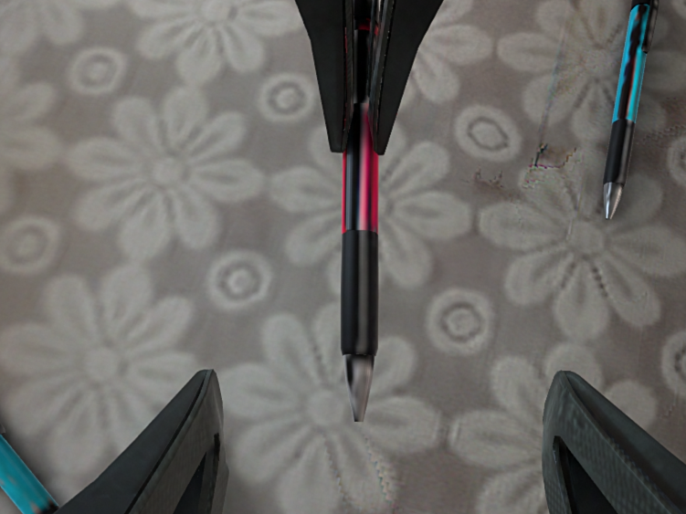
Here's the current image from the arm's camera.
How far does the camera sit from the surface at (60, 58), in meters? Number only.
Answer:
0.289
How far does the camera sit from the teal pen at (645, 31), in meters? Number only.
Answer:
0.270
How far does the camera sit from the surface at (77, 237), in meters? Number only.
Answer:
0.259
How far does the camera sit from the surface at (60, 147), in meters? Number only.
Answer:
0.273
